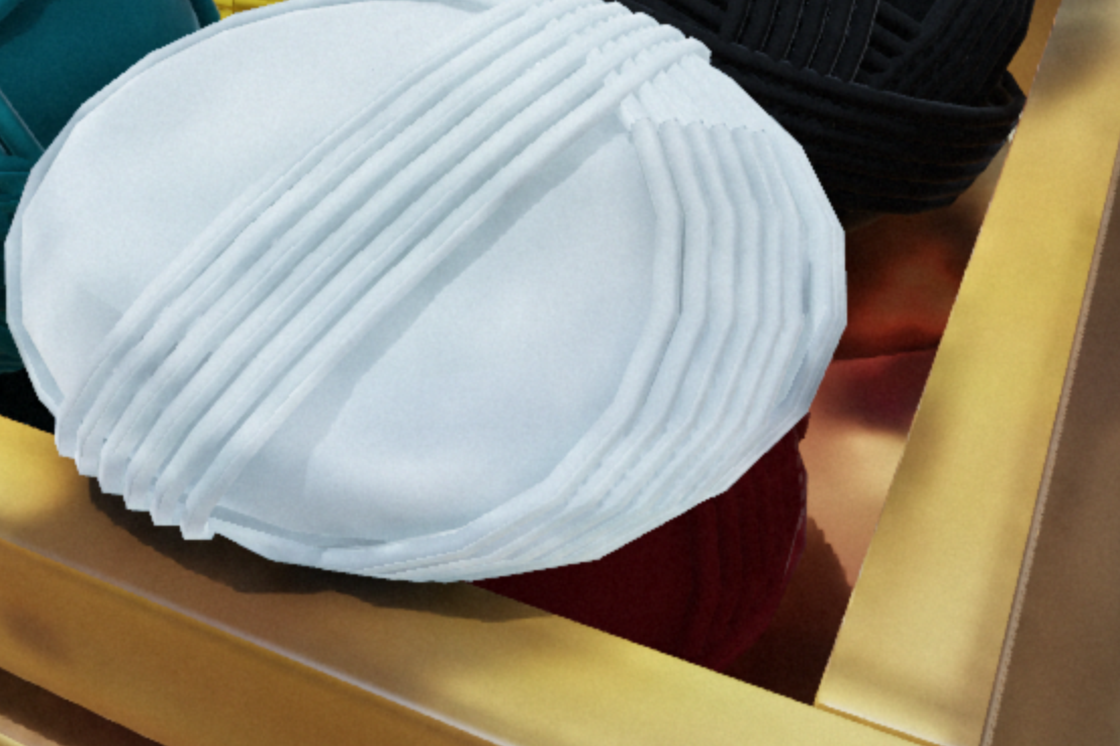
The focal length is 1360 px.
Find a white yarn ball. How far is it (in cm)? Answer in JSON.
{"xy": [449, 275], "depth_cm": 12.0}
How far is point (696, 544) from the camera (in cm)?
16.9
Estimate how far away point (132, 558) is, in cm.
13.4
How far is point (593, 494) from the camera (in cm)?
11.5
